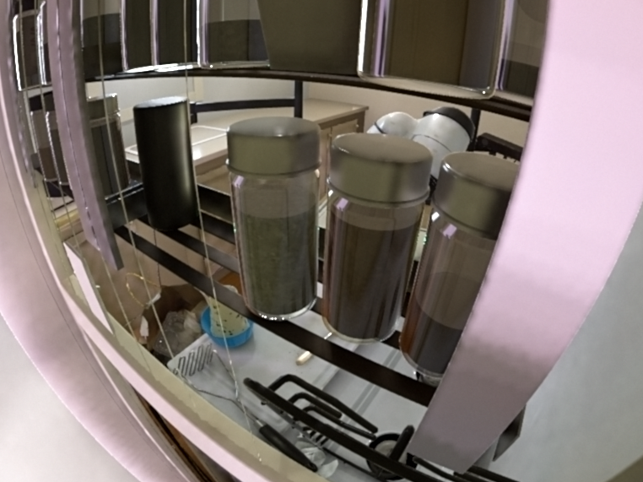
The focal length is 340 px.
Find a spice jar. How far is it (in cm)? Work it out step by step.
Pixel: (370, 283)
Opposite edges: (324, 233), (417, 244)
Apparent span = √((417 − 324)² + (244 − 233)²) = 94 px
True span ≈ 4.1 cm
Depth = focal length × true span / apparent span = 340 × 4.1 / 94 = 14.8 cm
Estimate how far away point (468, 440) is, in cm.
11.0
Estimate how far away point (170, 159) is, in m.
0.22
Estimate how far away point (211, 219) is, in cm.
27.2
